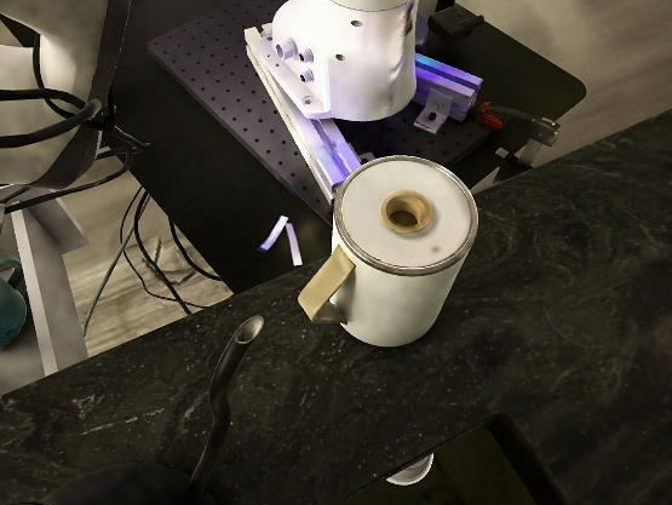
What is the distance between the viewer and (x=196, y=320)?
1.399ft

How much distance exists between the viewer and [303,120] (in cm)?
63.2

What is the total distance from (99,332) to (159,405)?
1045mm

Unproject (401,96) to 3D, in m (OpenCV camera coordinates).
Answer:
(0.079, -0.190, 0.619)

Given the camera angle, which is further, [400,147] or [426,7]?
[426,7]

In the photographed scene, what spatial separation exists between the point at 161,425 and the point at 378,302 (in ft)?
0.621

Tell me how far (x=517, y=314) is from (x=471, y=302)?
0.039 metres

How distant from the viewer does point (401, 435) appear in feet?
1.268

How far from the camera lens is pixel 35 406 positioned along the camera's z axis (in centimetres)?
38.8

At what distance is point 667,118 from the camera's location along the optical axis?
55.9 cm

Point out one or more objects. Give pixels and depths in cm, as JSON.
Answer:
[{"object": "white canister", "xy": [374, 306], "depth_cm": 35.7}]

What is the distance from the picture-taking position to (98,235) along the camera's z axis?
1.462 meters

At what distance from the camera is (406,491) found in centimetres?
95.0

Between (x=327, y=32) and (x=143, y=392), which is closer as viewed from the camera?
(x=143, y=392)

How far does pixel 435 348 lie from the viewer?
42.1 cm

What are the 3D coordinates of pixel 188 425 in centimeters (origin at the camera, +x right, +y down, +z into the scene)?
(-11.1, 13.0, 38.5)

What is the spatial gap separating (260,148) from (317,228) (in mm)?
137
